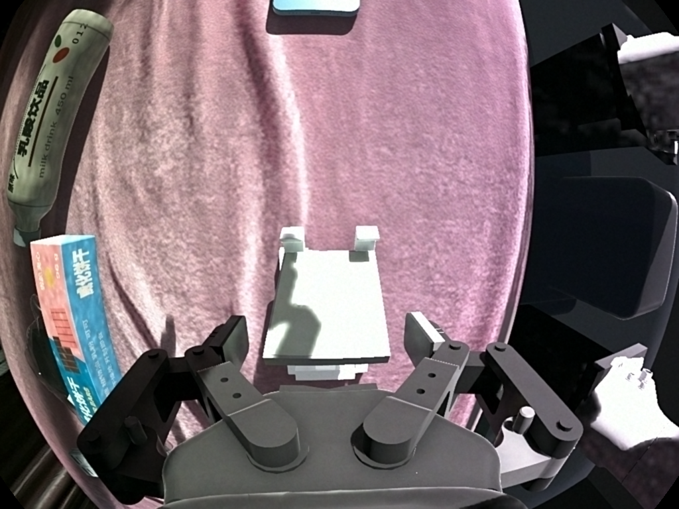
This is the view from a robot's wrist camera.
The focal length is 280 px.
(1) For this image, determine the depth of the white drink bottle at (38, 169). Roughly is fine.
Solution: about 13 cm
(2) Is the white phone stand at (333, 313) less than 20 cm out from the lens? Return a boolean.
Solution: true
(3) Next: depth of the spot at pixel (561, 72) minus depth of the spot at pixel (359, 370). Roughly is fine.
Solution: about 6 cm
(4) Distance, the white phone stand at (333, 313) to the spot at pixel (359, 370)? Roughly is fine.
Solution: about 10 cm
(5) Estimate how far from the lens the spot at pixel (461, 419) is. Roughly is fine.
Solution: about 26 cm
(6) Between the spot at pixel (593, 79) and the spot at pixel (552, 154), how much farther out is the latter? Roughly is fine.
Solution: about 25 cm
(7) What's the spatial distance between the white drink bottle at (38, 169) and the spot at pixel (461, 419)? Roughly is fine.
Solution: about 49 cm
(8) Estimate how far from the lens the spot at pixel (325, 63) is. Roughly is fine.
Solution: about 18 cm
